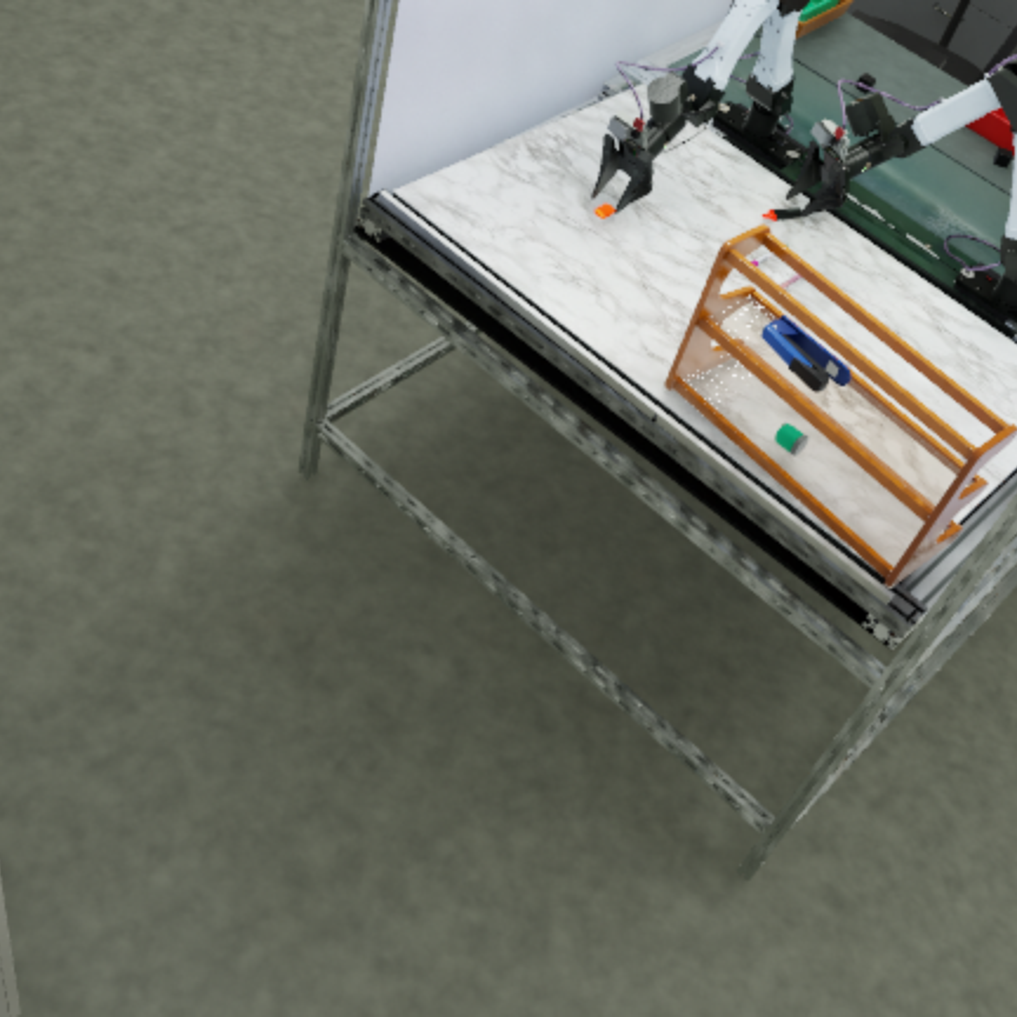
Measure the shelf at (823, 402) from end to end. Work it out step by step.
Actual span ~ 50.5 cm
Endpoints: (697, 301), (960, 512)
Span in the image = sqrt((960 - 697)**2 + (512 - 301)**2) = 337 px
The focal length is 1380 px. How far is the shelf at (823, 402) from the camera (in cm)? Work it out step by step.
Depth = focal length * actual span / span in the image = 1380 * 50.5 / 337 = 206.8 cm
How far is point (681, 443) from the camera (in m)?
2.22
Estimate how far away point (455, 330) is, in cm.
242.0
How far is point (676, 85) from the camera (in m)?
2.42
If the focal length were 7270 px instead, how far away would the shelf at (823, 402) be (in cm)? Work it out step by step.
Depth = focal length * actual span / span in the image = 7270 * 50.5 / 337 = 1089.4 cm
